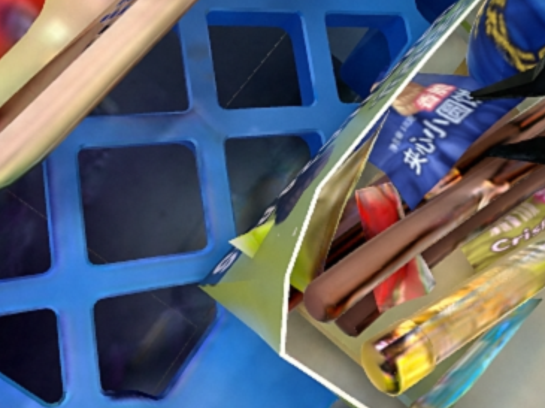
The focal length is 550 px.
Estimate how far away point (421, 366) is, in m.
0.23
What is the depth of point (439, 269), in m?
0.28
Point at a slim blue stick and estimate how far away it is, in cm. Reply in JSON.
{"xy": [423, 405], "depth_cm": 25.1}
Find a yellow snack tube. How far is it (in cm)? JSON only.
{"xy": [439, 328], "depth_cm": 24.4}
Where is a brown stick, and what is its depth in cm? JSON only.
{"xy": [385, 254], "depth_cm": 21.6}
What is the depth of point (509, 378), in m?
0.27
